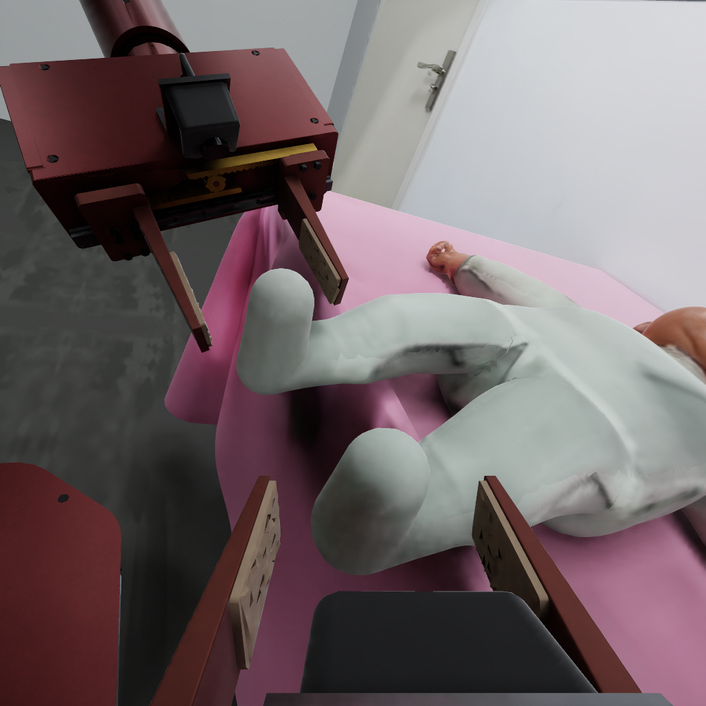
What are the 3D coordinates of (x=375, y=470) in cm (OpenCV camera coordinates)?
(0.6, 3.2, 10.0)

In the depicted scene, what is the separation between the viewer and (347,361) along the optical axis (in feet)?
0.637

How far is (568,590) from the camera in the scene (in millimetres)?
76

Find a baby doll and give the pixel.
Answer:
(613,435)

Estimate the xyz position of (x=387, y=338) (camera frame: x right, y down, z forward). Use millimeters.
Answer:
(19, -8, 206)

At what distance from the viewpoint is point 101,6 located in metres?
0.200

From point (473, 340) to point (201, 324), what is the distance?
0.149 metres

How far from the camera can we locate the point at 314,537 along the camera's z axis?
0.136 meters

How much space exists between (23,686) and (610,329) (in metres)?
0.687

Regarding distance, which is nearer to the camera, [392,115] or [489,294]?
[489,294]

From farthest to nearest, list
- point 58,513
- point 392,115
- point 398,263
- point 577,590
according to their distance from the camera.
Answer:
point 392,115 → point 58,513 → point 398,263 → point 577,590

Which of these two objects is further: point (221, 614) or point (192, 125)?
point (192, 125)

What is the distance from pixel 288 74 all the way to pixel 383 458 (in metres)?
0.219

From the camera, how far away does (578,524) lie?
184 millimetres

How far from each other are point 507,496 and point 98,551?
62.2 centimetres

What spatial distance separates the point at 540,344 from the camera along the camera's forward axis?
20.9 cm

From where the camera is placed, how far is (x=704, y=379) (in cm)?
26.7

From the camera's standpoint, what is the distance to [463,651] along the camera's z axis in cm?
3.1
